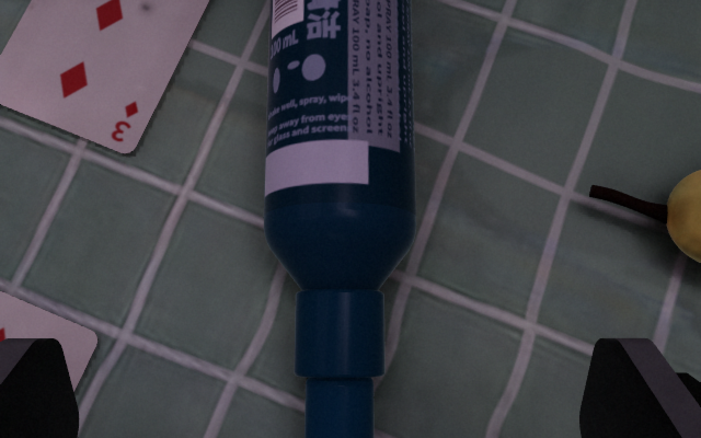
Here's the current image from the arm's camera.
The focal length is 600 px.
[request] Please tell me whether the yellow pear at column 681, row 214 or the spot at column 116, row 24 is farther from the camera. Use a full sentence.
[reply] Ranking the yellow pear at column 681, row 214 and the spot at column 116, row 24 by depth, the farther comes out as the spot at column 116, row 24.
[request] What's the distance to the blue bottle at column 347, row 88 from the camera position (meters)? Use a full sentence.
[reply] The blue bottle at column 347, row 88 appears at a camera distance of 0.152 meters.
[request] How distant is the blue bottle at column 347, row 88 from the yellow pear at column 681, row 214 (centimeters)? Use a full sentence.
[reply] The straight-line distance between the yellow pear at column 681, row 214 and the blue bottle at column 347, row 88 is 10.0 centimeters.
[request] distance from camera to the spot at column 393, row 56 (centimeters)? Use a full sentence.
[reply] From the viewpoint of this photo, the spot at column 393, row 56 is 15.9 centimeters away.
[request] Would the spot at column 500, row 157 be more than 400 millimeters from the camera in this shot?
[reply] no
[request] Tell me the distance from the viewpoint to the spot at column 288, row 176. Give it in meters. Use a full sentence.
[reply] The range from the camera to the spot at column 288, row 176 is 0.151 meters.
